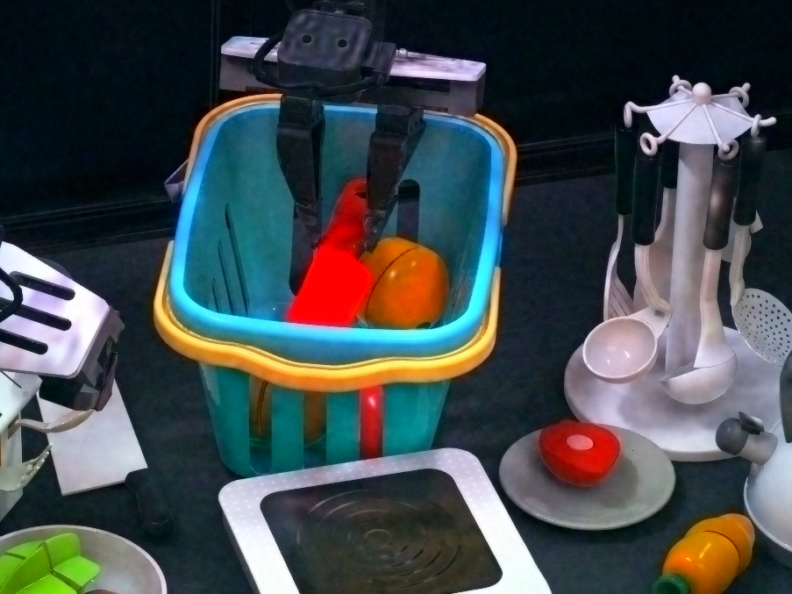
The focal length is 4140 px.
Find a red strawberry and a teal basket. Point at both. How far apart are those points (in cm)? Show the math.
Red strawberry: at (578, 455), depth ≈ 235.7 cm
Teal basket: at (456, 215), depth ≈ 247.7 cm
Offset across the image ≈ 15.3 cm
Depth offset = 247.7 - 235.7 = 12.0 cm
Total distance = √(offset across the image² + depth offset²) = √(15.3² + 12.0²) = 19.4 cm
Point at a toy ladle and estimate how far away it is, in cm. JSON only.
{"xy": [614, 354], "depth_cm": 241.4}
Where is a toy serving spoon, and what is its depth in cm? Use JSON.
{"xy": [686, 386], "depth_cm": 239.1}
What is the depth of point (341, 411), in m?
2.32
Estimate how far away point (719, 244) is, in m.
2.35
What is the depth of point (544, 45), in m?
2.62
